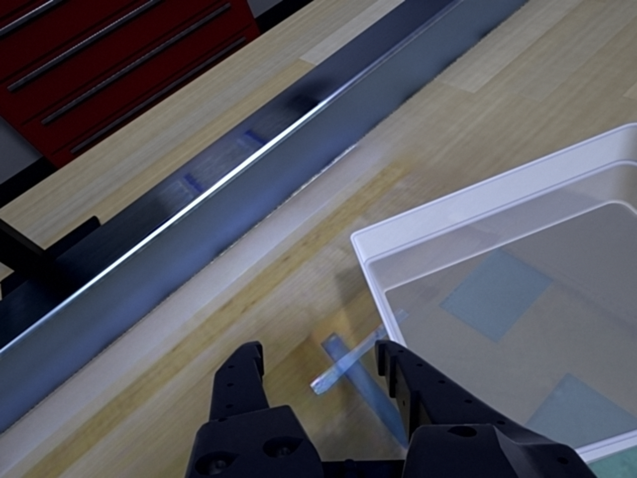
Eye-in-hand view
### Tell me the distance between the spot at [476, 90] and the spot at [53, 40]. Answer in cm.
I'd say 187.2 centimeters.

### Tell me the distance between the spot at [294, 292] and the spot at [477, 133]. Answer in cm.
I'd say 17.8 centimeters.

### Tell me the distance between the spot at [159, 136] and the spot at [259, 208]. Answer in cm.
I'd say 21.8 centimeters.

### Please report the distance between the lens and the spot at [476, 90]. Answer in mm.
About 327 millimeters from the camera.

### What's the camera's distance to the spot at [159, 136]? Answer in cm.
That's 44.9 centimeters.

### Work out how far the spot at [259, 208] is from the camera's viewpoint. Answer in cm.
30.4 centimeters, roughly.

